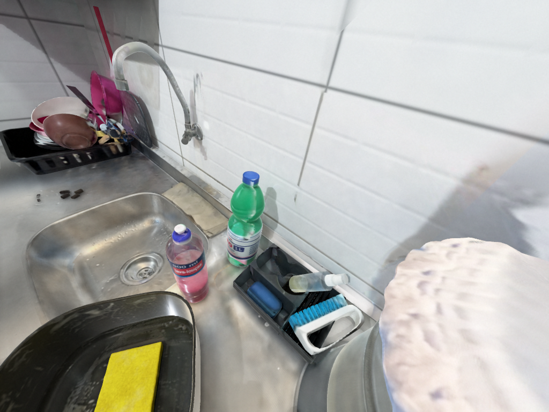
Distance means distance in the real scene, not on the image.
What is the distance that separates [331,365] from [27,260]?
2.426 feet

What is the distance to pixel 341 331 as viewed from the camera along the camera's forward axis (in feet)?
1.417

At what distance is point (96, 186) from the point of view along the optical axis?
691 mm

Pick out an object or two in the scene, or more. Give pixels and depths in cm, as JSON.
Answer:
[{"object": "beige folded cloth", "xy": [214, 223], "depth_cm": 62.4}, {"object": "pink dish soap bottle", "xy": [194, 278], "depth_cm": 36.1}, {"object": "green bleach bottle", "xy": [239, 237], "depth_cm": 43.8}, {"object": "brown bowl", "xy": [79, 138], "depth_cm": 69.3}]

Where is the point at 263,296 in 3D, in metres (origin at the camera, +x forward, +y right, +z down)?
(0.434, -0.026, 0.212)

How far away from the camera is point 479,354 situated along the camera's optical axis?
0.335 ft

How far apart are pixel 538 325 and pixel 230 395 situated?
1.373 ft

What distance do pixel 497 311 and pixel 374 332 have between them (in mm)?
125

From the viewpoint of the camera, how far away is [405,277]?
140 mm

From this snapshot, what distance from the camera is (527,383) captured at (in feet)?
0.308

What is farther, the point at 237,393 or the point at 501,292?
the point at 237,393

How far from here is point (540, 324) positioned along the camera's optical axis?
0.388 ft

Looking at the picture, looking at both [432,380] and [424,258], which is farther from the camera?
[424,258]

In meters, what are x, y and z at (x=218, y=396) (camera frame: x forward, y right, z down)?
(0.327, -0.099, 0.338)

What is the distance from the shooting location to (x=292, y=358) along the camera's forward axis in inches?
15.02

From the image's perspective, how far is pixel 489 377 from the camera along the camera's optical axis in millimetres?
95

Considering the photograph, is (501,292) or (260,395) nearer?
(501,292)

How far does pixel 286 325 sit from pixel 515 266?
383mm
